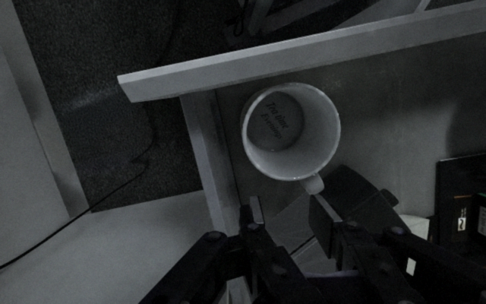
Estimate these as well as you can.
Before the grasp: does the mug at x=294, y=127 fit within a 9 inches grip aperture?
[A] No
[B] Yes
B
